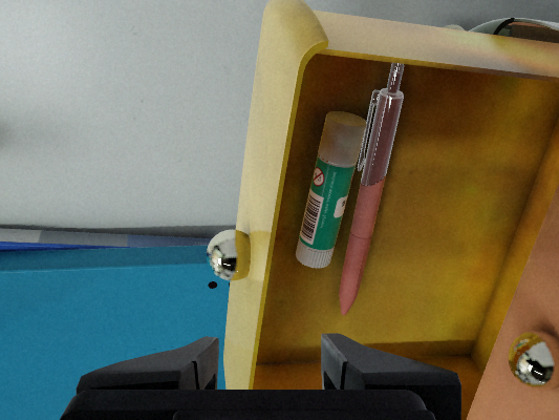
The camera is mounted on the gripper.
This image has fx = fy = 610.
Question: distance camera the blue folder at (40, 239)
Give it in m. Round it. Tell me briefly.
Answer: Roughly 0.40 m from the viewpoint.

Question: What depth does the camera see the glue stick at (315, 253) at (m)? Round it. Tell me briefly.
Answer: Looks like 0.31 m.

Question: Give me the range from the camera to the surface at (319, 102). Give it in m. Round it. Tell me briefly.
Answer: Close to 0.29 m.

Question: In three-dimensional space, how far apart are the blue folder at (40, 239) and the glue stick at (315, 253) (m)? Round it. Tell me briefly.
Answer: About 0.20 m, straight-line.

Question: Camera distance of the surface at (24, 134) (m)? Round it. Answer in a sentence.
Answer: It's roughly 0.38 m from the lens.

